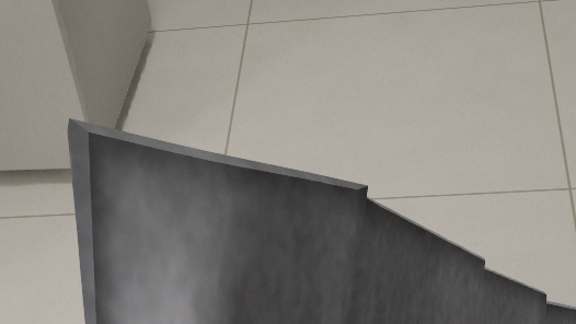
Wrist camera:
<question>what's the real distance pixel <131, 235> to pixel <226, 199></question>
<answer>approximately 18 mm</answer>
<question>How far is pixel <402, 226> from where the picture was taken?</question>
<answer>approximately 221 mm</answer>
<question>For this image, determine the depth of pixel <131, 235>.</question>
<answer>approximately 148 mm</answer>
